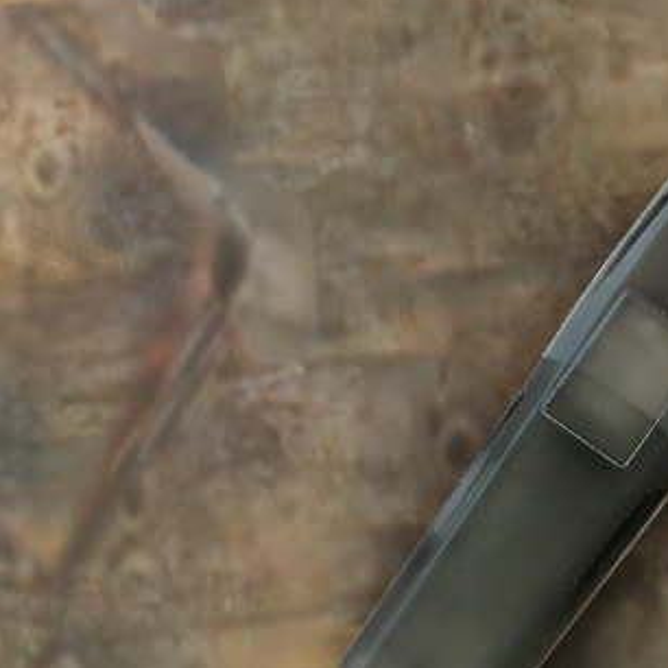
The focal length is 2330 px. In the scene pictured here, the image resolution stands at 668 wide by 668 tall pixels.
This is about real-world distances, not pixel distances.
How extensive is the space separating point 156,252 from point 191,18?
0.045 metres

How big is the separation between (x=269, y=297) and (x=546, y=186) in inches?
2.08

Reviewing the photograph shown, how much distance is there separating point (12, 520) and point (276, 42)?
0.322 feet

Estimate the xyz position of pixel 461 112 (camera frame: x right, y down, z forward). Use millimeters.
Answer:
(23, -40, 416)

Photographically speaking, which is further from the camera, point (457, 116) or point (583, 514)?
point (457, 116)

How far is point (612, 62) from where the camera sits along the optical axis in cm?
41.6

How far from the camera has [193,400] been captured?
0.406m

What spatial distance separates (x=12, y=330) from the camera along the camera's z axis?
413 mm

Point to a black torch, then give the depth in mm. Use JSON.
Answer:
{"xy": [553, 474], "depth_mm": 368}

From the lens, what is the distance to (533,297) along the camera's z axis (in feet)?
1.331

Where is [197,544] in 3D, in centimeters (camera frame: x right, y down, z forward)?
(-2.3, 3.6, 39.9)

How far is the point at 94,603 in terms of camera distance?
398 mm

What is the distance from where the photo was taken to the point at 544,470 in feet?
1.208

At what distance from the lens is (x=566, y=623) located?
14.70 inches

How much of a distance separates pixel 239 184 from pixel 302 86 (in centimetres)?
2.2

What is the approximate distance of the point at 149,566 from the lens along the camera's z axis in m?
0.399
